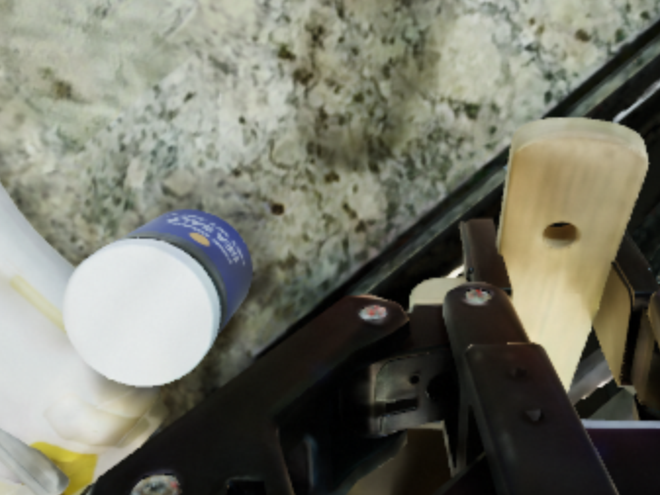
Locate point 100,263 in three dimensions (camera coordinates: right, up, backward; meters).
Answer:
(-0.096, -0.007, -0.318)

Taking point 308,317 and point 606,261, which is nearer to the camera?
point 606,261

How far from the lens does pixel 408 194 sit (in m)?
0.380

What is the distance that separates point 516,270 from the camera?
0.481 ft

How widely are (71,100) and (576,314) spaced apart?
313 millimetres

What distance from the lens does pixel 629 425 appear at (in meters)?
0.094

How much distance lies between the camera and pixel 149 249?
12.37 inches

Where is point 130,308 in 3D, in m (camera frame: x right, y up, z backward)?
(-0.085, -0.026, -0.321)

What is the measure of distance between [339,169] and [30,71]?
0.542ft

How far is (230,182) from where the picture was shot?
389mm

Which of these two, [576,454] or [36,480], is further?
[36,480]

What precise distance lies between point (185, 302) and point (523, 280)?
199 mm

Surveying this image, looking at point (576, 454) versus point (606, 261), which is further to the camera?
point (606, 261)

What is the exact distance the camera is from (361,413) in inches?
4.81

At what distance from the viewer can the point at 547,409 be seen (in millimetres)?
86

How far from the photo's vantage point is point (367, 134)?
1.229 ft

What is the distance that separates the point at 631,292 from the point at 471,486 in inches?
2.44
